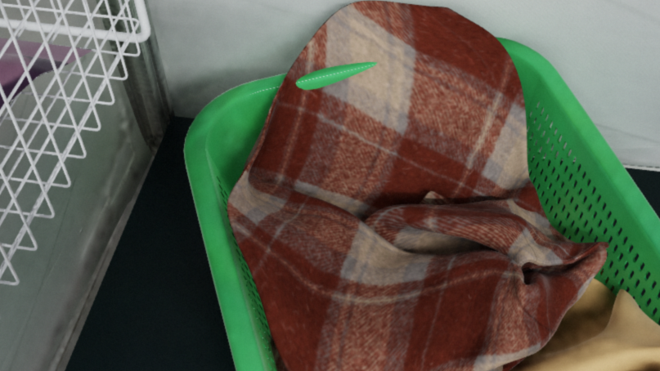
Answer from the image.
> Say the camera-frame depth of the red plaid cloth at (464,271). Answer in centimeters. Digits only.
54.0
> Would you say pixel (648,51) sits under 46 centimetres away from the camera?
No.
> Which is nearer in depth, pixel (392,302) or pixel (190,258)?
pixel (392,302)
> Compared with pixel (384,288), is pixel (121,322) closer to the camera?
No.
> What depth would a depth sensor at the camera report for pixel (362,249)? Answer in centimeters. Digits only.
59.0
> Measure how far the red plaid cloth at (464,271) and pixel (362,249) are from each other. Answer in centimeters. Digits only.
7.7
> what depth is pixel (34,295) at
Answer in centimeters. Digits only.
65.0
